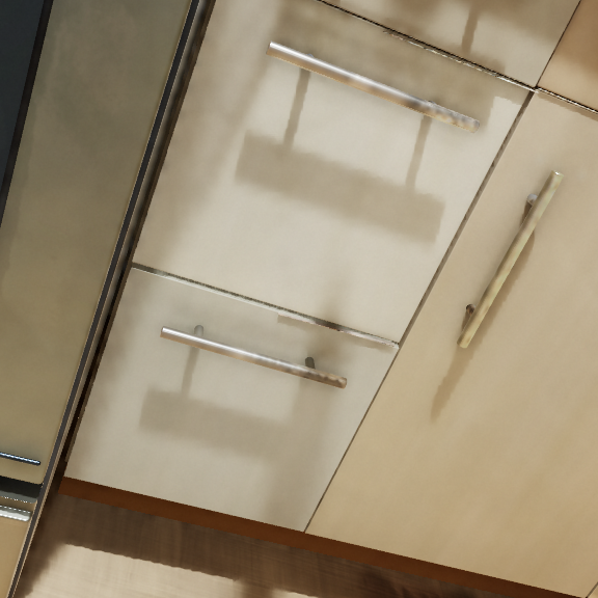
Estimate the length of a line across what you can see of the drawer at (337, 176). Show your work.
Actual span ≈ 29.4 cm
Endpoints: (179, 112), (458, 226)
Span in pixels = √((458 - 179)² + (226 - 112)²) = 301 px
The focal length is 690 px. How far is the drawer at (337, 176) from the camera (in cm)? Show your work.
Distance = focal length × actual span / span in pixels = 690 × 29.4 / 301 = 67.4 cm
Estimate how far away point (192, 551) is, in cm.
92.2
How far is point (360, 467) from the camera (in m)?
0.805
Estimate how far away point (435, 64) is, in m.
0.617
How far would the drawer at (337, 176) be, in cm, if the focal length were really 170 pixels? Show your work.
Distance = focal length × actual span / span in pixels = 170 × 29.4 / 301 = 16.6 cm
